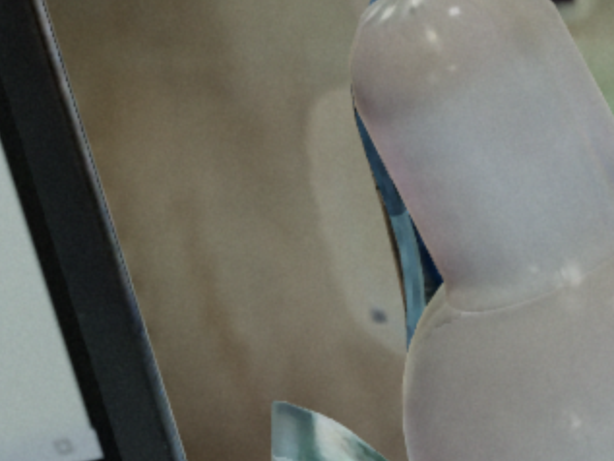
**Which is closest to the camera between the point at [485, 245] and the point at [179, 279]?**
point at [485, 245]

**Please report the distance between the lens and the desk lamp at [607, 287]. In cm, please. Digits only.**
92.9

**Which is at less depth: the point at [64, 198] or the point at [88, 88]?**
point at [64, 198]

